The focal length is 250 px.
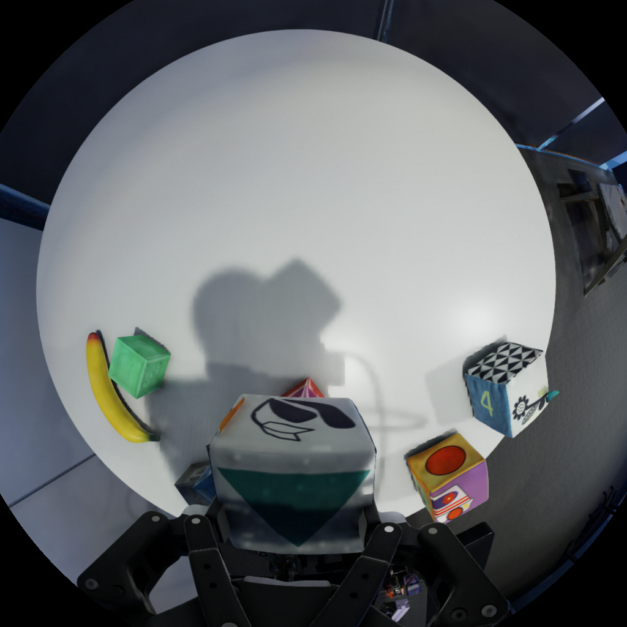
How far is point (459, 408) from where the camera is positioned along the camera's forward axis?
10.88 inches

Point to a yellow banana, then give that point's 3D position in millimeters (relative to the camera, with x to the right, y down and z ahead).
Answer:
(106,402), at (-286, 123, 244)

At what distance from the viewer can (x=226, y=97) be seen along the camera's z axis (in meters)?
0.284

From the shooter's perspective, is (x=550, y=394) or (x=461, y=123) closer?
(x=550, y=394)

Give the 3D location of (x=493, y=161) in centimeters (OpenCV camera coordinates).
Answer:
(29.9, -25.2, 28.1)

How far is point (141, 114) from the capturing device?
0.285m

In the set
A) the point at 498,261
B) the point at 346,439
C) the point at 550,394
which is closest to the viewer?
the point at 346,439

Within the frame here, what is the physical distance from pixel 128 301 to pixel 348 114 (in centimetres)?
41.3

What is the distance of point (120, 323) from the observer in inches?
11.00

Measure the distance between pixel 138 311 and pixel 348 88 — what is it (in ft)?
1.525

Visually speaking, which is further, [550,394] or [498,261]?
[498,261]

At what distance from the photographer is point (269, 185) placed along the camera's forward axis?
28.1 centimetres

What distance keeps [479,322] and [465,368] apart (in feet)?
0.208

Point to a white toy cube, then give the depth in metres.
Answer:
(314, 463), 0.092 metres

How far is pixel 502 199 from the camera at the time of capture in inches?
11.04

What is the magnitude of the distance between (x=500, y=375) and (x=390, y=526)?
0.221 m

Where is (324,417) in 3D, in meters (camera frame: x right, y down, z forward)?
(0.006, 0.057, 0.128)

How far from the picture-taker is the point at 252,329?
0.914 ft

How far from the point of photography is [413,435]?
27.6 centimetres

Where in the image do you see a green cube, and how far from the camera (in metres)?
(141, 371), 0.225 metres
